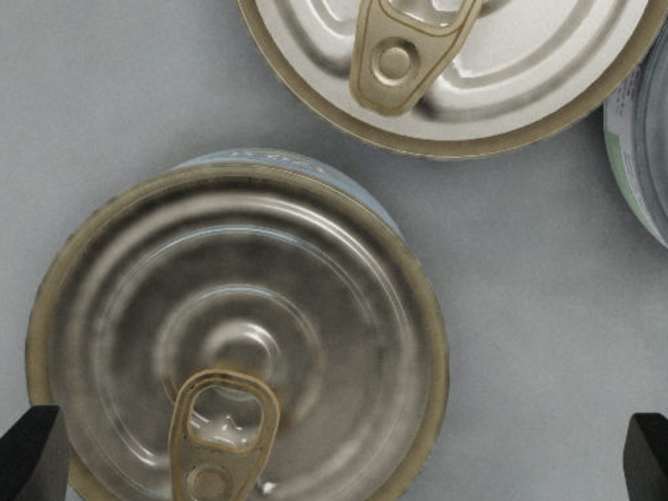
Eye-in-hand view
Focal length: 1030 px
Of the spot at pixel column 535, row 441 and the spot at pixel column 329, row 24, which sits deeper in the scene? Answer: The spot at pixel column 535, row 441
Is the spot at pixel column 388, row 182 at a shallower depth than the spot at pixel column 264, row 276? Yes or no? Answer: No
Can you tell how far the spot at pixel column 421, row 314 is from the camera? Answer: 208 mm
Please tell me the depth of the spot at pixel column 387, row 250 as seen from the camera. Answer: 205 mm
